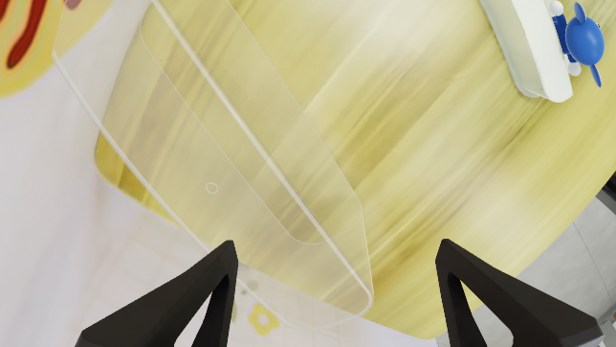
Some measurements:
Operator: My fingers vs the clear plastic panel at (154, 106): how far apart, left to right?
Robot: 3.8 inches left
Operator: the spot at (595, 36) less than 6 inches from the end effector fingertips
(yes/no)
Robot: no
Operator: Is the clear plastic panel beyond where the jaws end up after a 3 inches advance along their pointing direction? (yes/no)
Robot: no
